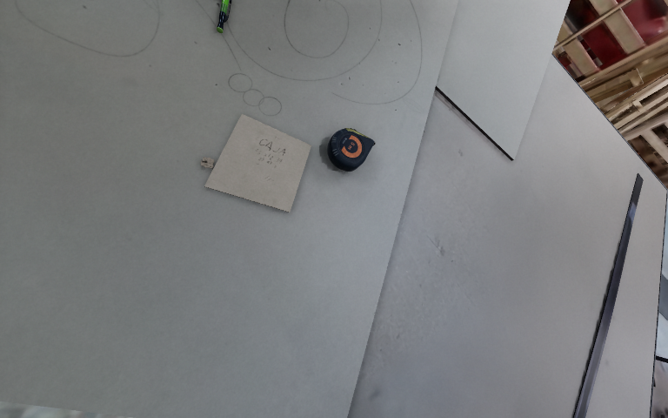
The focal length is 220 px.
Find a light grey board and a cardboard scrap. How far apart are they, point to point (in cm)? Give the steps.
Light grey board: at (499, 96), depth ≈ 56.0 cm
Cardboard scrap: at (271, 151), depth ≈ 33.2 cm
Difference in the image plane ≈ 55.9 cm
Depth difference = 56.0 - 33.2 = 22.8 cm
Total distance = √(difference in the image plane² + depth difference²) = √(55.9² + 22.8²) = 60.4 cm
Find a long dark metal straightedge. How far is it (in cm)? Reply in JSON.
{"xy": [592, 371], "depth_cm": 50.1}
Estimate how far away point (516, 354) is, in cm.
44.4
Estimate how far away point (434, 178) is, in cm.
45.1
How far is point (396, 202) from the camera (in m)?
0.397
